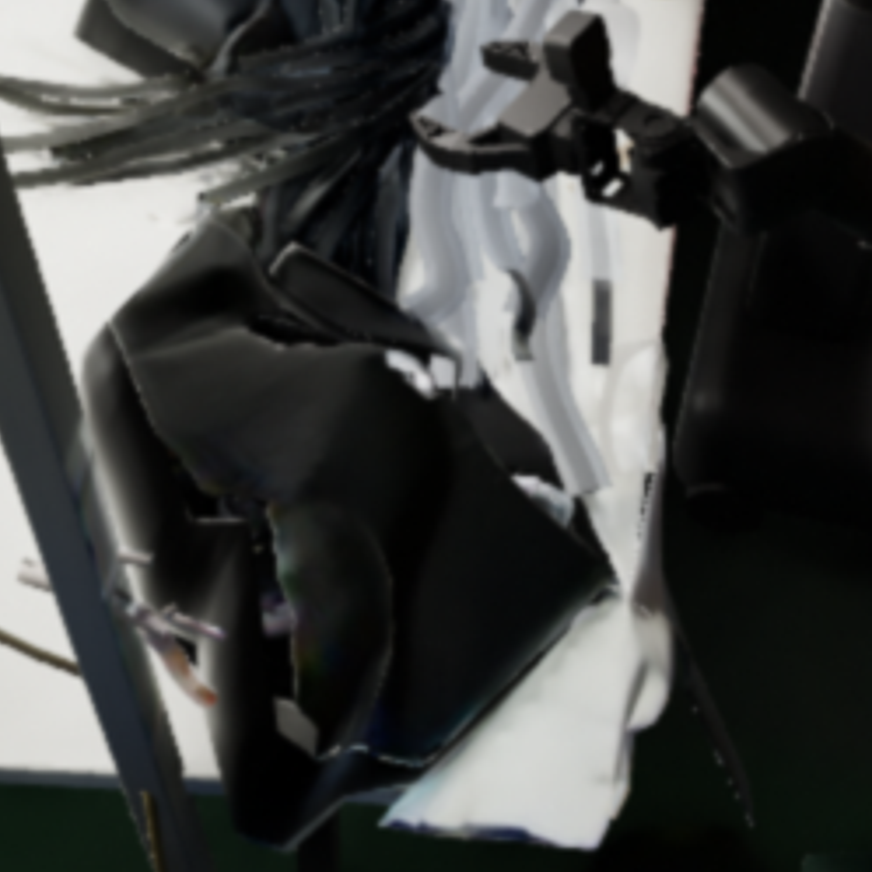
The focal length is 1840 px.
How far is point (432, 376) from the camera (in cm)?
166.4
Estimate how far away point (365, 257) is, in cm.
177.5
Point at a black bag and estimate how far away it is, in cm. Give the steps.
Location: (428, 621)
Edge pixels: (178, 239), (455, 749)
Apparent size = sqrt((455 - 178)^2 + (749 - 239)^2) = 580 px
Physical size ≈ 50.1 cm
Distance = focal length * physical size / apparent size = 1840 * 50.1 / 580 = 158.9 cm
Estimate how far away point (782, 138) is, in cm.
142.3
